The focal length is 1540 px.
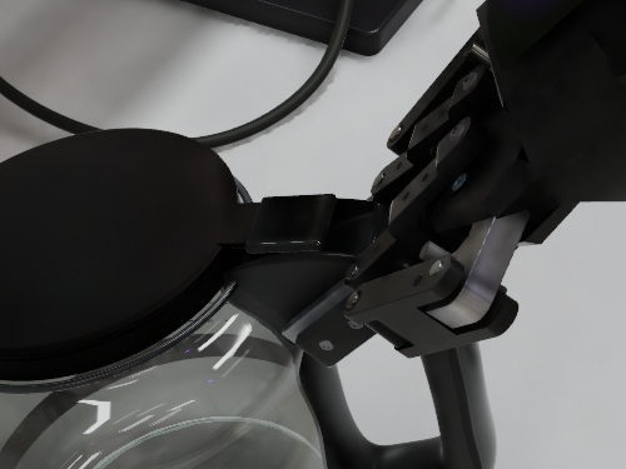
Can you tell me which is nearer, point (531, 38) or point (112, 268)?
point (531, 38)

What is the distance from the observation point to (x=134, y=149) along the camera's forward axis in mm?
548

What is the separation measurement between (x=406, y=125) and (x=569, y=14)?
12.1 centimetres

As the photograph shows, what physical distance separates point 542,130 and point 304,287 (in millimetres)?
115

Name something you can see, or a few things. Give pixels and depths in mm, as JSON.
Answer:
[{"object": "glass coffee carafe", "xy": [197, 439], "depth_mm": 491}]

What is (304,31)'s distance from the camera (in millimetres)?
874

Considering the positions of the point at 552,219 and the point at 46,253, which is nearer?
the point at 552,219

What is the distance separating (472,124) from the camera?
44.1cm

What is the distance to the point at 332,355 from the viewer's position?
0.495 m

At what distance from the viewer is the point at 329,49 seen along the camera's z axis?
2.753 ft

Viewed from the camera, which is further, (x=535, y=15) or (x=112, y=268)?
(x=112, y=268)

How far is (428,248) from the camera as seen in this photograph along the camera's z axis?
42.7 centimetres

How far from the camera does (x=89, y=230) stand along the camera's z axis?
514 mm

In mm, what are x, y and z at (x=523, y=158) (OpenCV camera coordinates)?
(65, -23, 477)

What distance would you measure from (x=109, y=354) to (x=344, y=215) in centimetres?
9.0

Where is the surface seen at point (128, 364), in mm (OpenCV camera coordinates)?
(-58, 41, 480)

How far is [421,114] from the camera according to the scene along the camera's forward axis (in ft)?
1.665

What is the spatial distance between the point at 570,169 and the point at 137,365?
15.2 cm
